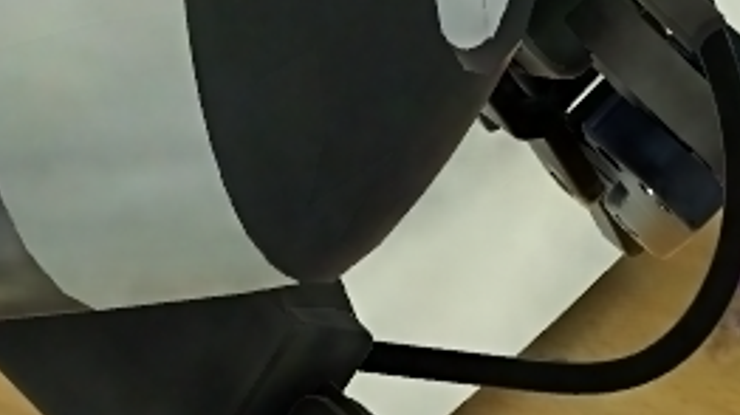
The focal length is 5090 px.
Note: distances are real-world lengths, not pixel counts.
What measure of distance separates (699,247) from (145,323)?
0.779 feet

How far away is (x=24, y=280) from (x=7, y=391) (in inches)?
13.97

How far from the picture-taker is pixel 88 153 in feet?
1.808

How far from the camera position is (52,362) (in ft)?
2.245

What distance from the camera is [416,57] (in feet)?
1.839

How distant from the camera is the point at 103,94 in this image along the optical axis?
1.791 ft

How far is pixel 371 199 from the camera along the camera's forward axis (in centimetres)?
57.0

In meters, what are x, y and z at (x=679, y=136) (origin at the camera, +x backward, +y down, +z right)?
(-0.758, -0.011, 0.046)

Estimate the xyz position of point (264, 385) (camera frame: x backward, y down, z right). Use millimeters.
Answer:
(-669, 23, -14)

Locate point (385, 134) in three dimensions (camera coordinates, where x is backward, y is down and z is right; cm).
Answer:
(-56.3, -0.8, 0.2)

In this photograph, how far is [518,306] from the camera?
895 millimetres

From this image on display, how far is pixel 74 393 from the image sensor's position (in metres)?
0.682

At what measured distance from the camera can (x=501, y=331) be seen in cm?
89.4

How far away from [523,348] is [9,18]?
1.196 feet

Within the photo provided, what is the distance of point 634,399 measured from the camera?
2.923ft
